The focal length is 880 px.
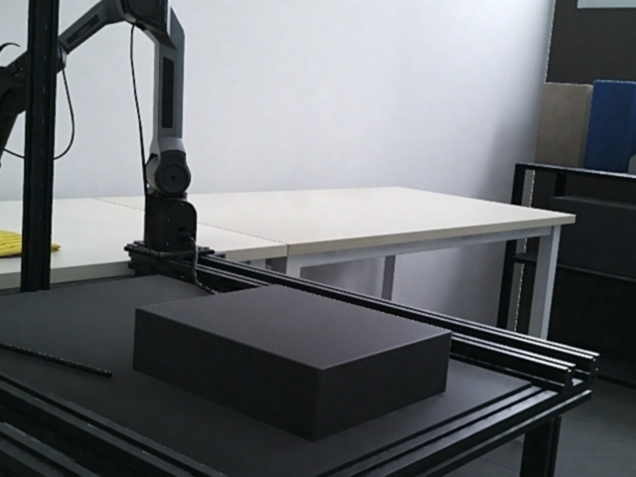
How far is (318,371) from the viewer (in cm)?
78.7

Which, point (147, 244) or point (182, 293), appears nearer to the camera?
point (182, 293)

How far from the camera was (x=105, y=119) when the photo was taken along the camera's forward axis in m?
2.246

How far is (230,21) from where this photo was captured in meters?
2.501

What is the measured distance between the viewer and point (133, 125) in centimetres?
231.4

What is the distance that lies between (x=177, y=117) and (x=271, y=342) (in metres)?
0.707

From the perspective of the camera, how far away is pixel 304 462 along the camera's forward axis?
0.753 meters

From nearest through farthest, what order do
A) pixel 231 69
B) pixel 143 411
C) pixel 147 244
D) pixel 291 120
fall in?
pixel 143 411, pixel 147 244, pixel 231 69, pixel 291 120

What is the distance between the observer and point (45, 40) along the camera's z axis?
1.207 m

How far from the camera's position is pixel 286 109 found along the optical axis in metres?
2.732

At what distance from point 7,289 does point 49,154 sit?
27.1 cm

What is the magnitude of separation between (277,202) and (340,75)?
2.053 ft

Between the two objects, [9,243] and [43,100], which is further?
[9,243]

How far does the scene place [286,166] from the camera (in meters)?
2.774

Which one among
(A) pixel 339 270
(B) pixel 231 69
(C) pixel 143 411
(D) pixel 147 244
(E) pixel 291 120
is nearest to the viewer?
(C) pixel 143 411

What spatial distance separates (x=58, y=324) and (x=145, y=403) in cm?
29.9

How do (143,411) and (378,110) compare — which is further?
(378,110)

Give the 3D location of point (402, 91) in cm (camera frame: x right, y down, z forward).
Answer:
(30.3, -52.4, 315.9)

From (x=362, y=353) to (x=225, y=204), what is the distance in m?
1.540

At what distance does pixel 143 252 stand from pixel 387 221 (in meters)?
0.944

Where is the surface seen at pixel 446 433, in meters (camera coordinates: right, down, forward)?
(0.126, 0.192, 0.869)

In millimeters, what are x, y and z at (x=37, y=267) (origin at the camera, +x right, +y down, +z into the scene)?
(-401, 42, 1257)

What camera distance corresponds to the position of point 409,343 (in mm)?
897
